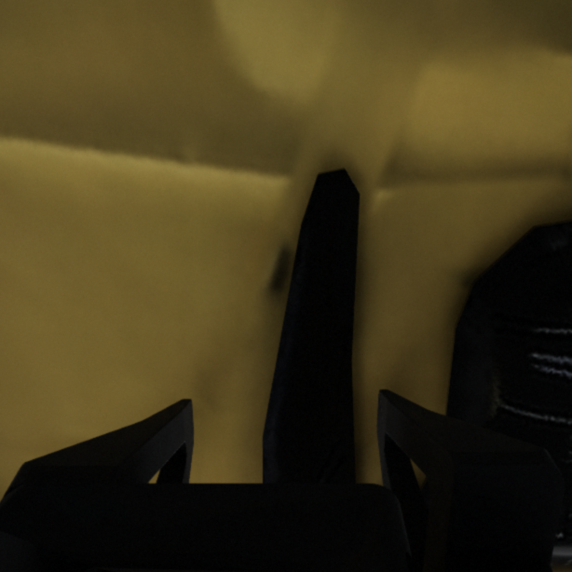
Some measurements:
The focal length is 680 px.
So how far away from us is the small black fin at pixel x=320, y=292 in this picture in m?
I'd estimate 0.187 m.
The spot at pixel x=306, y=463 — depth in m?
The spot at pixel x=306, y=463 sits about 0.207 m away.
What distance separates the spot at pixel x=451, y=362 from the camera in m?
0.196 m.
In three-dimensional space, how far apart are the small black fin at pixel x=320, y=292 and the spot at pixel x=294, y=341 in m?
approx 0.017 m
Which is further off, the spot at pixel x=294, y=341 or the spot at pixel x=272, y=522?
Farther: the spot at pixel x=294, y=341
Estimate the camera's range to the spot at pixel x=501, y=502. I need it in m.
Looks like 0.124 m.
